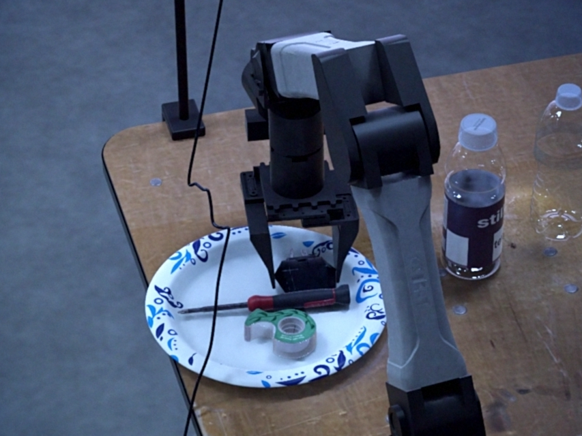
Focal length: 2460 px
Checking: how far is the green tape dispenser at x=283, y=324 from my camera right now? Round it.
approx. 2.6 metres
Please tell me the depth of the black cable at x=209, y=200 as seen from the camera. Round it.
approx. 2.5 metres
I want to know how far the clear bottle at x=483, y=174 is from the black cable at x=209, y=200. Round it.
approx. 0.3 metres
